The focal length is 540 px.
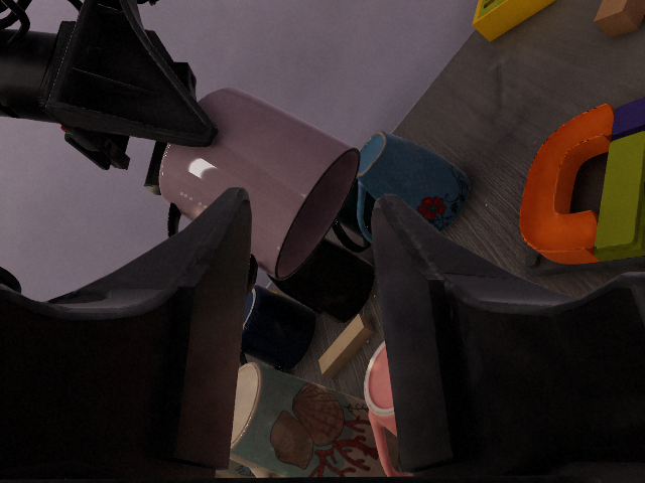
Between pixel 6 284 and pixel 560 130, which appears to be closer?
pixel 560 130

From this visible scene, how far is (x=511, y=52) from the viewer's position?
0.61 m

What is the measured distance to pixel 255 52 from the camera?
0.77 metres

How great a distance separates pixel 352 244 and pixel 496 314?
558 millimetres

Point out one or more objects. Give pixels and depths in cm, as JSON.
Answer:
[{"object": "orange curved toy", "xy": [552, 240], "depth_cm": 40.5}, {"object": "light wooden block", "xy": [361, 329], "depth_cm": 56.5}]

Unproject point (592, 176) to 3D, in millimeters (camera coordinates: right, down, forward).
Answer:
(215, -52, 429)

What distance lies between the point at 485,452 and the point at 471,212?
1.587 feet

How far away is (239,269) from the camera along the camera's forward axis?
12.9 centimetres

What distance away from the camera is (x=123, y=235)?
0.88 metres

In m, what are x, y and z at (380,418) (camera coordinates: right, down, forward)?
(0.037, 0.112, 0.339)

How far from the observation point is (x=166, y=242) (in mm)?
102

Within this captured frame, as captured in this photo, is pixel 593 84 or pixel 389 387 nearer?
pixel 389 387

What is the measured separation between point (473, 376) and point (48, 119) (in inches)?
13.84

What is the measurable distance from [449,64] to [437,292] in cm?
70.2

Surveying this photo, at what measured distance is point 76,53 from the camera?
27.6 cm

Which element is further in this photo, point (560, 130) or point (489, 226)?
point (489, 226)

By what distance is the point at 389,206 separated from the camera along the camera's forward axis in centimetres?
13.2

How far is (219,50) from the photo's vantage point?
762 millimetres
